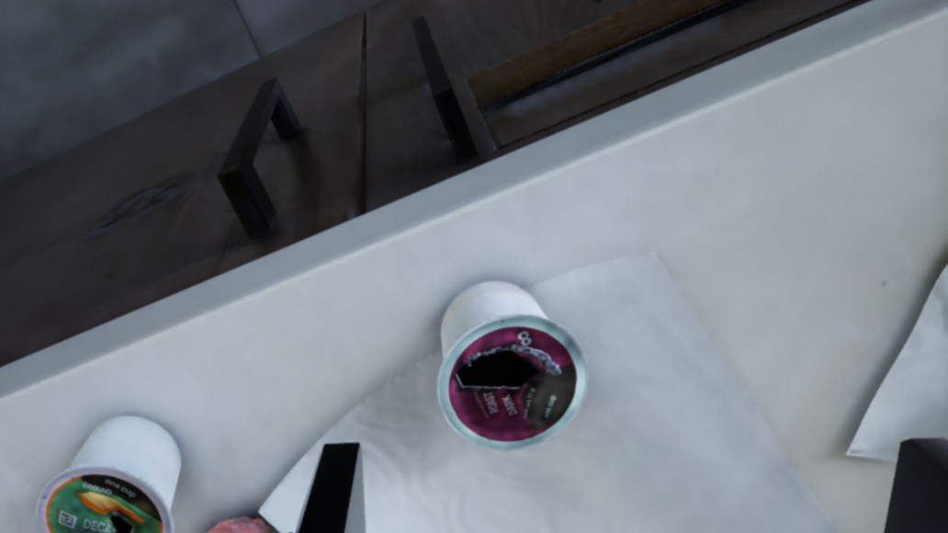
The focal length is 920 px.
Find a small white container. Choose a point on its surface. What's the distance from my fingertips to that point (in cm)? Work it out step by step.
Where the fingertips would meet: pixel (606, 464), depth ≈ 16.5 cm
Small white container: pixel (129, 528), depth ≈ 34.6 cm
Forward = object depth - fingertip depth = 34.6 - 16.5 = 18.1 cm
Right of the fingertips ≈ -13.0 cm
Down from the fingertips ≈ 4.1 cm
Distance = √(forward² + right² + down²) = √(18.1² + (-13.0)² + 4.1²) = 22.7 cm
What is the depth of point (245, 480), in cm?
38.3
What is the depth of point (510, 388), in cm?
30.7
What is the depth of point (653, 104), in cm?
33.3
